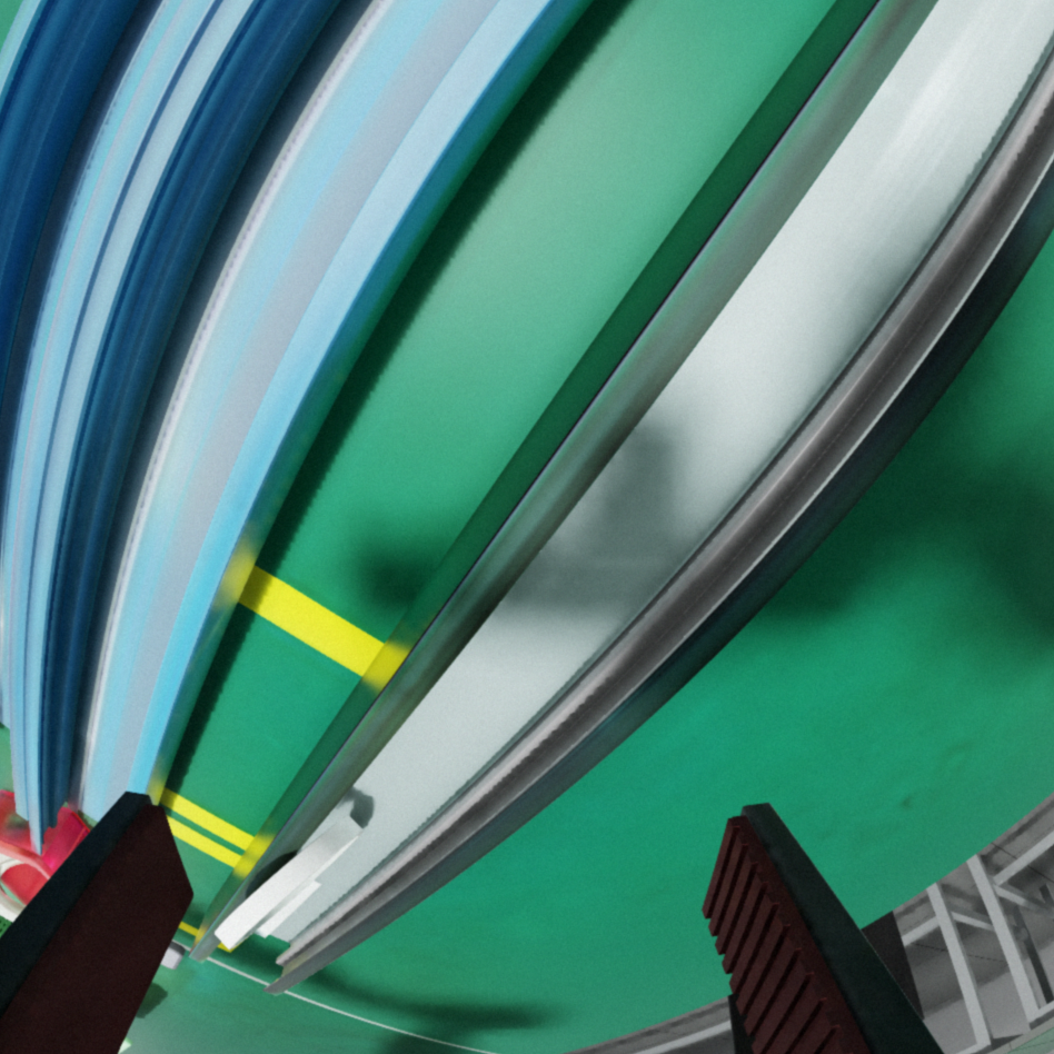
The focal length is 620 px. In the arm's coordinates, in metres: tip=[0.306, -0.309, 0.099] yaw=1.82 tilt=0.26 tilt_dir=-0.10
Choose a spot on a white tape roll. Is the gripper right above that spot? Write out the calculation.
White tape roll: at (298, 875)
Where the gripper would land: (477, 622)
Offset right in the image ≈ -0.066 m
Offset up in the image ≈ -0.118 m
Image right, in the arm's axes = (cos(yaw), sin(yaw)) = (cos(1.82), sin(1.82)) = (-0.247, 0.969)
Image up, in the arm's axes = (-sin(yaw), cos(yaw)) = (-0.969, -0.247)
Move = offset right × image right + offset up × image up = -0.066 × (-0.247, 0.969) + (-0.118) × (-0.969, -0.247) = (0.131, -0.035) m
Goal = tip + move = (0.306, -0.309) + (0.131, -0.035) = (0.437, -0.344) m
Distance to move = √(0.131² + (-0.035)²) = 0.136 m
Lined up (within 0.02 m)? 0.136 ≥ 0.02, so no
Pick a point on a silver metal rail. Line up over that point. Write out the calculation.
Silver metal rail: at (553, 616)
Where the gripper would land: (477, 622)
Offset right in the image ≈ 0.021 m
Offset up in the image ≈ -0.028 m
Image right, in the arm's axes = (cos(yaw), sin(yaw)) = (cos(1.82), sin(1.82)) = (-0.247, 0.969)
Image up, in the arm's axes = (-sin(yaw), cos(yaw)) = (-0.969, -0.247)
Move = offset right × image right + offset up × image up = 0.021 × (-0.247, 0.969) + (-0.028) × (-0.969, -0.247) = (0.022, 0.027) m
Goal = tip + move = (0.306, -0.309) + (0.022, 0.027) = (0.328, -0.282) m
Distance to move = √(0.022² + 0.027²) = 0.035 m
Lined up already (within 0.02 m)? 0.035 ≥ 0.02, so no
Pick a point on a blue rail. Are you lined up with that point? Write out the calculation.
Blue rail: at (147, 463)
Where the gripper would land: (477, 622)
Offset right in the image ≈ -0.115 m
Offset up in the image ≈ 0.022 m
Image right, in the arm's axes = (cos(yaw), sin(yaw)) = (cos(1.82), sin(1.82)) = (-0.247, 0.969)
Image up, in the arm's axes = (-sin(yaw), cos(yaw)) = (-0.969, -0.247)
Move = offset right × image right + offset up × image up = -0.115 × (-0.247, 0.969) + 0.022 × (-0.969, -0.247) = (0.007, -0.117) m
Goal = tip + move = (0.306, -0.309) + (0.007, -0.117) = (0.313, -0.426) m
Distance to move = √(0.007² + (-0.117)²) = 0.117 m
Lined up (within 0.02 m)? 0.117 ≥ 0.02, so no
